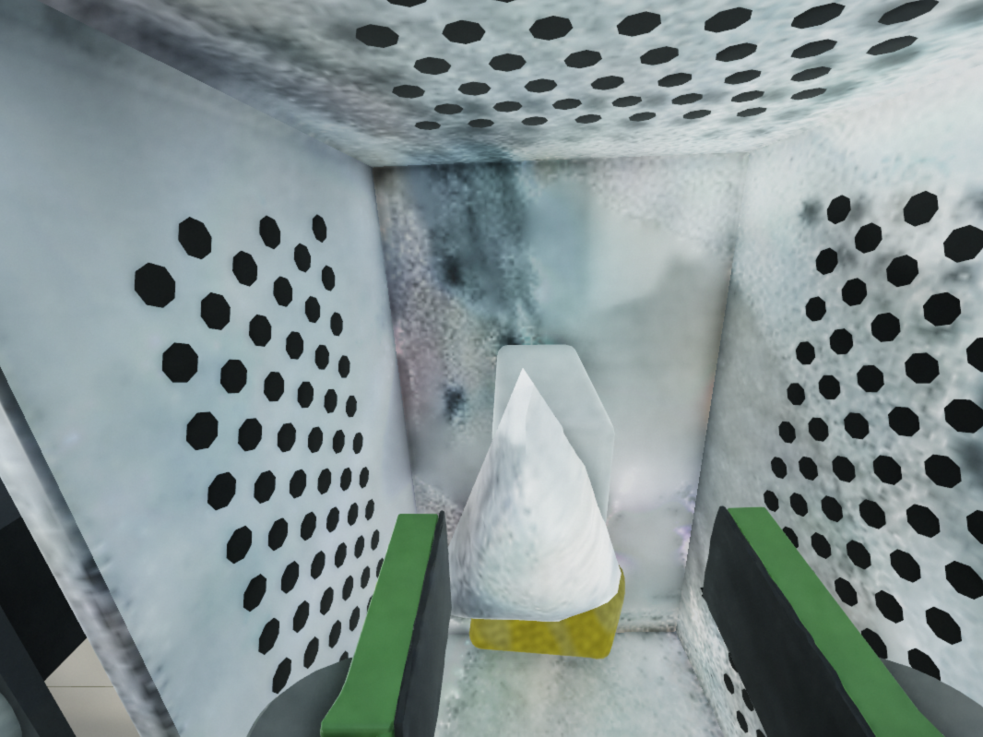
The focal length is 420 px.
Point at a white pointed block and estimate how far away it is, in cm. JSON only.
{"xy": [520, 550], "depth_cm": 8.8}
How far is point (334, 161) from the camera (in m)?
0.12
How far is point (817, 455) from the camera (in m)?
0.12
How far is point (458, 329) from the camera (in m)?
0.16
